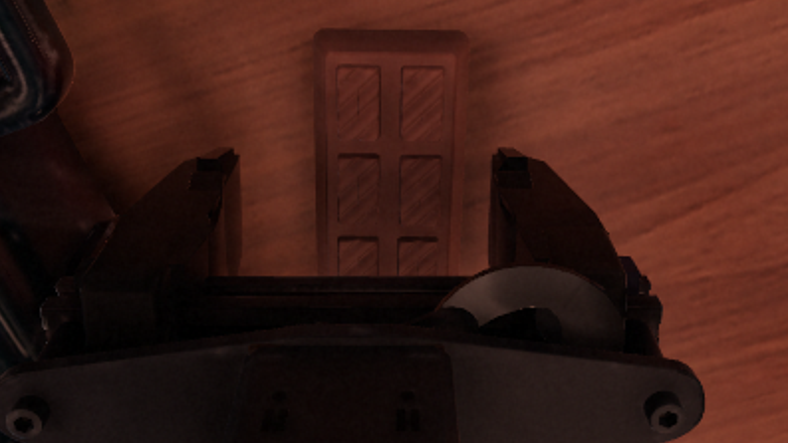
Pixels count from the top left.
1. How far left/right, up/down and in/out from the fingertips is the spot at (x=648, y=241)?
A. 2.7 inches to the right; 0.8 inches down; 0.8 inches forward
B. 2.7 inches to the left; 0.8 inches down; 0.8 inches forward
A. 2.7 inches to the right; 0.8 inches down; 0.8 inches forward
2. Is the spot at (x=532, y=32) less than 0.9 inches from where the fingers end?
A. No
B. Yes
A. No
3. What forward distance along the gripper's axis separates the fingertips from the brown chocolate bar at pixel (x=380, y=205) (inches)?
0.4 inches
